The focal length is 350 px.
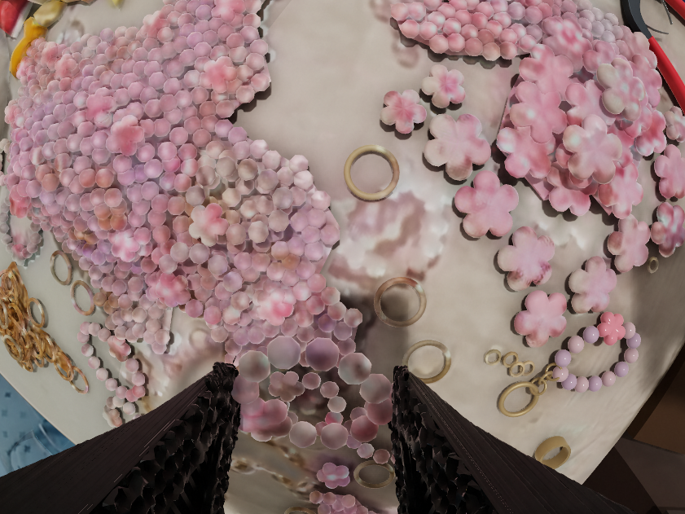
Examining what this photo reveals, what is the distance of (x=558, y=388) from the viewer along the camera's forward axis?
6.04 inches

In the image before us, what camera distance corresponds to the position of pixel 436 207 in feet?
0.47

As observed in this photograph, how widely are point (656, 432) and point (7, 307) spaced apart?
0.75 metres

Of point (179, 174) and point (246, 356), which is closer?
point (246, 356)

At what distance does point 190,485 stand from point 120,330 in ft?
0.44

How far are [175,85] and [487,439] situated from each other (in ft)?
0.52

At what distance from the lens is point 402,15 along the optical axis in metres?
0.12

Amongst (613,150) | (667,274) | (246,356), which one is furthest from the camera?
(667,274)

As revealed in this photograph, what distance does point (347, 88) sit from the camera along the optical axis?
5.43 inches

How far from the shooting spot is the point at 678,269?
13.3cm

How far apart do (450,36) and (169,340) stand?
0.654ft

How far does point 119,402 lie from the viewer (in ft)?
0.59

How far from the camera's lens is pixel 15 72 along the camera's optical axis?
148mm

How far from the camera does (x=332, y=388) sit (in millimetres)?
157

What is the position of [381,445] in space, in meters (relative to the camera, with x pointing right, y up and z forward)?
(0.021, -0.101, 0.170)

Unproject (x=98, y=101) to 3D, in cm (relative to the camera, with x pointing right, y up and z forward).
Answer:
(-10.3, 6.6, 11.5)
